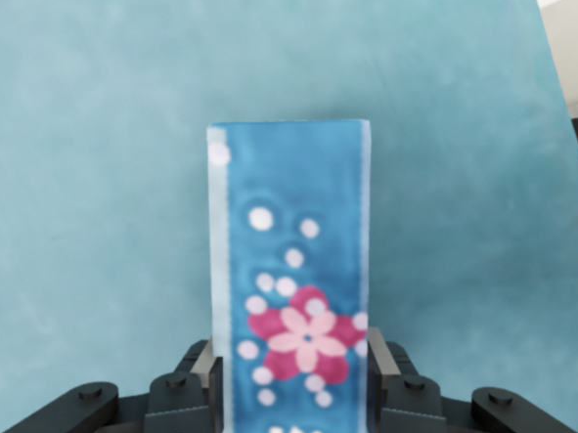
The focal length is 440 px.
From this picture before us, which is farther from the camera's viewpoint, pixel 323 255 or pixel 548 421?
pixel 323 255

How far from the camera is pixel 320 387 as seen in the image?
127mm

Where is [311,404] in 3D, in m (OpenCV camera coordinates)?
(0.007, 0.054, 0.128)

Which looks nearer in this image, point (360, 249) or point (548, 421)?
point (548, 421)

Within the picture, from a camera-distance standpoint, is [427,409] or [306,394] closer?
[427,409]

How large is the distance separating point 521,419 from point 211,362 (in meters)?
0.076

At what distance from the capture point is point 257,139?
0.386 ft

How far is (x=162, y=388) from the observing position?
4.16 inches

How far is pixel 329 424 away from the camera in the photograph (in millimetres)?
129

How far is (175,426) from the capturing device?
0.082 meters

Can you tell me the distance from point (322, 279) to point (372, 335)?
0.105 feet

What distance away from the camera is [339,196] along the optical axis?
0.120 meters

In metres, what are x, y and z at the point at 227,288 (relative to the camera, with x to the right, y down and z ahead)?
(-0.017, 0.020, 0.123)

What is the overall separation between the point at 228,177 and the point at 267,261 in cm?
2.5

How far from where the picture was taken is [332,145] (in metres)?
0.118

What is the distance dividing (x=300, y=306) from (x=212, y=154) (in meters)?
0.048

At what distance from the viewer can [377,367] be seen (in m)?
0.119

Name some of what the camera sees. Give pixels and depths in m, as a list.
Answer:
- long blue box (277, 329): 0.125 m
